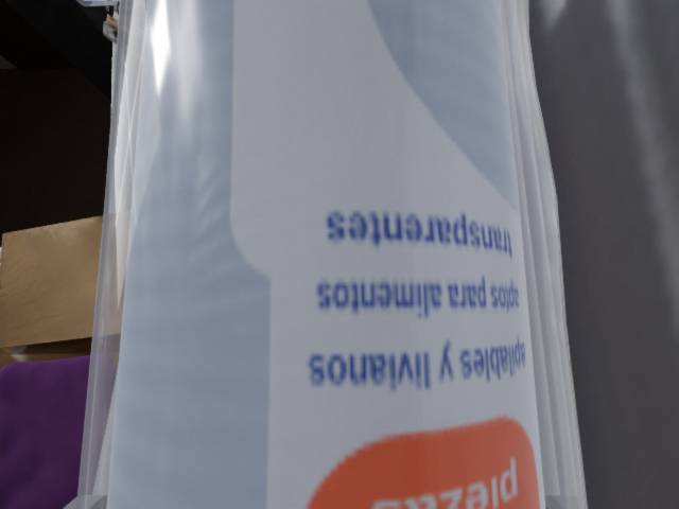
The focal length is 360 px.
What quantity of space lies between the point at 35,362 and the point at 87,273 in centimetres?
8.4

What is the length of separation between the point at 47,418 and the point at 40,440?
17 mm

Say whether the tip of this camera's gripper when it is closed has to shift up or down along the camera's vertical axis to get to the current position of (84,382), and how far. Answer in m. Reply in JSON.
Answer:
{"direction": "down", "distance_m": 0.052}

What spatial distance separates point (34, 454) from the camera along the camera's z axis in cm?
29.3

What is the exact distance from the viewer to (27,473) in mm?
290

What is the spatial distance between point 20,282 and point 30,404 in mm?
107

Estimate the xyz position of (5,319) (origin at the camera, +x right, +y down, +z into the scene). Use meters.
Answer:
(-0.296, 0.058, 0.321)

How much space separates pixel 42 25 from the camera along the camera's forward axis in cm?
89.3

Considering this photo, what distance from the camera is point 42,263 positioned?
12.87 inches

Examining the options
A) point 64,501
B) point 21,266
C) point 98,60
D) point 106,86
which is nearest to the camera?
point 64,501

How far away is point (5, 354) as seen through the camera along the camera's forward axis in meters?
0.319

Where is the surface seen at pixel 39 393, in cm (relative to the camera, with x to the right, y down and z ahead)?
(-25.0, 11.6, 30.1)

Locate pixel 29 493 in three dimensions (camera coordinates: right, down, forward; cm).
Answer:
(-24.6, 19.0, 28.7)

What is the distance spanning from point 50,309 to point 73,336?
3.4 centimetres

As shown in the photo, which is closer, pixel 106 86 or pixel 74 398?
pixel 74 398

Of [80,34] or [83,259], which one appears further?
[80,34]

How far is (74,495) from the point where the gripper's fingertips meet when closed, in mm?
327

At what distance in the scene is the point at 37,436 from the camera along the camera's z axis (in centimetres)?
29.6

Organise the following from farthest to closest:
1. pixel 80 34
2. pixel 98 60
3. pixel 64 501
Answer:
1. pixel 98 60
2. pixel 80 34
3. pixel 64 501

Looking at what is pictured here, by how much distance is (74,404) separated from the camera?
0.300 meters

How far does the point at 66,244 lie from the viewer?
328mm

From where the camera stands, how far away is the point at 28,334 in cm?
31.8

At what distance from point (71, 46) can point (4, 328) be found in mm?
985

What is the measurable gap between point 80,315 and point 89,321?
0.011 metres

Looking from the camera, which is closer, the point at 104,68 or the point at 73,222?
the point at 73,222

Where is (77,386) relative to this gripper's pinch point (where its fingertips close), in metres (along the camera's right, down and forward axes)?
(-0.216, 0.055, 0.229)
